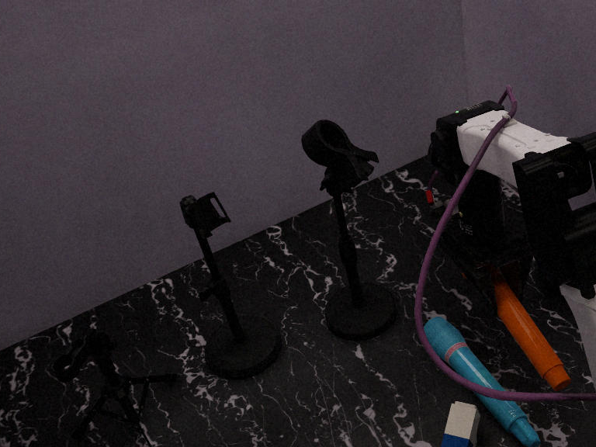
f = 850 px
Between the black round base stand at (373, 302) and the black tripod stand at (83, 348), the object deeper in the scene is the black round base stand.
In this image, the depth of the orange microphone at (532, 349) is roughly 3.5 ft.
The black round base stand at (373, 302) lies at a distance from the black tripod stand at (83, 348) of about 1.4 ft.
